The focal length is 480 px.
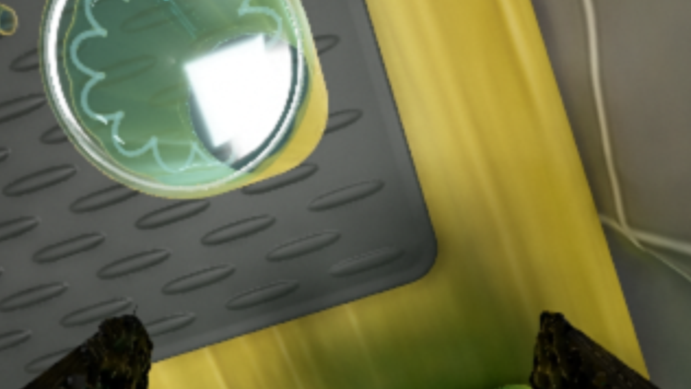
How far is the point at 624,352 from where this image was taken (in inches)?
11.16

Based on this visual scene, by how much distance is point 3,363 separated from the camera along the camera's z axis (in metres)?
0.273

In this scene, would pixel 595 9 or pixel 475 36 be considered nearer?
pixel 595 9

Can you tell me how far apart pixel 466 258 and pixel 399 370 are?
0.078 metres

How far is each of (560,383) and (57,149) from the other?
26.9 centimetres

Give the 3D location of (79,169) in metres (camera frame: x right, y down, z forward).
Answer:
(-0.147, -0.013, 0.263)

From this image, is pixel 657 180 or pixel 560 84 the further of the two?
pixel 560 84

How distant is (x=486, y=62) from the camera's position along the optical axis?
26.5 centimetres

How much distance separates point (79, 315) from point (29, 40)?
0.502ft

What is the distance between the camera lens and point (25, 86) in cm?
25.8

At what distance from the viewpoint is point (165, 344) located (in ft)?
0.897

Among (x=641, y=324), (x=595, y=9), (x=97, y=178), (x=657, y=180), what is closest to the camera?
(x=657, y=180)

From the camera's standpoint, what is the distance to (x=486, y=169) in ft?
0.889

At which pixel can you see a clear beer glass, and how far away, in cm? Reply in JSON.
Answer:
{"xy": [178, 22], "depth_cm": 12.5}

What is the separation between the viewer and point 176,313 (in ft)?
0.892

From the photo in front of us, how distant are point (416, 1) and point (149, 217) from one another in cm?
18.7

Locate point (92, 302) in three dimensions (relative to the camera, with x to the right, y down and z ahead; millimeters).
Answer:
(-147, 63, 270)

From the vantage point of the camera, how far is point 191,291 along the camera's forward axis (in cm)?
27.1
